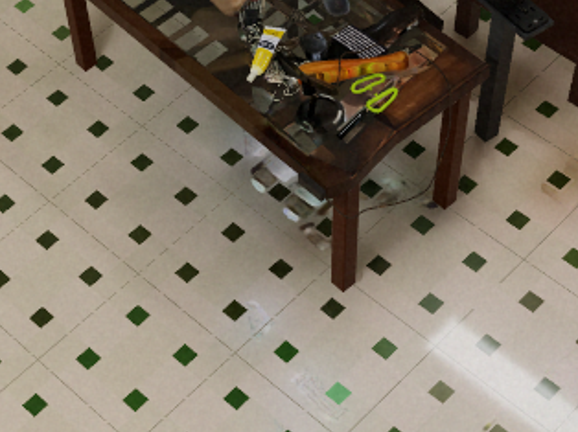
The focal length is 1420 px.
[INFO] the surface at (404, 76) z distance from camera: 3.04 metres
[INFO] the tan insole at (232, 0) depth (from camera): 3.17 metres
[INFO] the surface at (260, 8) depth (from camera): 3.17 metres
[INFO] distance from camera to the surface at (407, 56): 3.03 metres
[INFO] the surface at (260, 8)–the surface at (407, 56) distance: 0.36 metres
